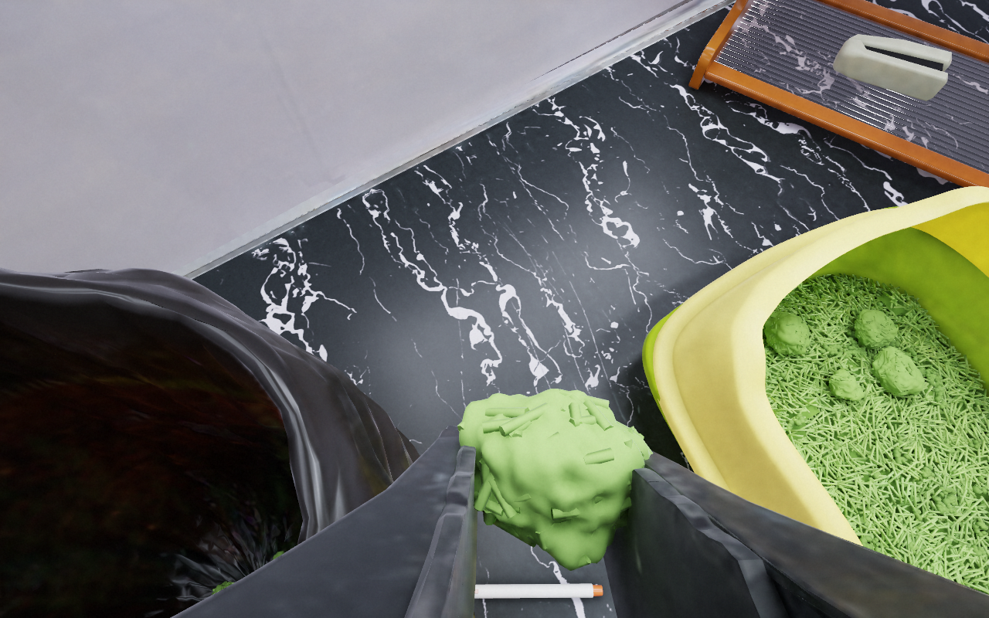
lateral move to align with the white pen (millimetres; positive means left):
-49
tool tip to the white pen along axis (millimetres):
114
